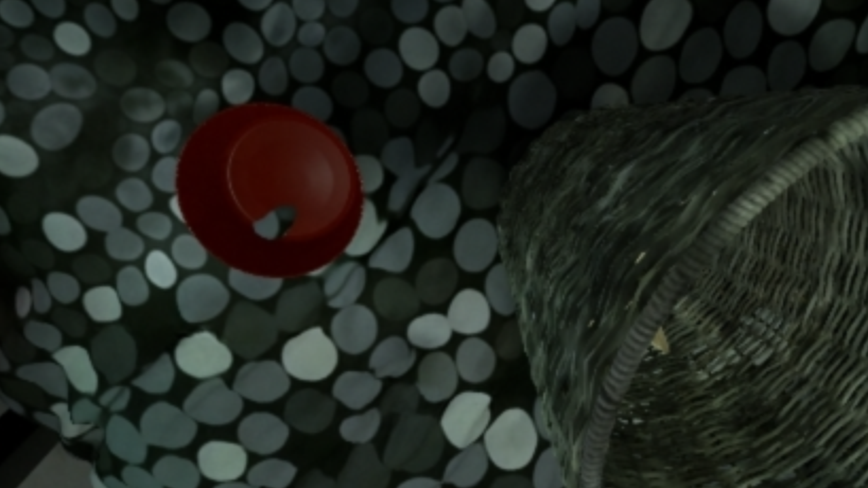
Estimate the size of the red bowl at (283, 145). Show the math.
True span ≈ 12.1 cm
Opposite edges: (202, 123), (337, 257)
Apparent span = √((337 − 202)² + (257 − 123)²) = 190 px
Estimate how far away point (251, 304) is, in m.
0.398
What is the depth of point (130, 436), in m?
0.415
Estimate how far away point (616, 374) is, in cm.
16.2
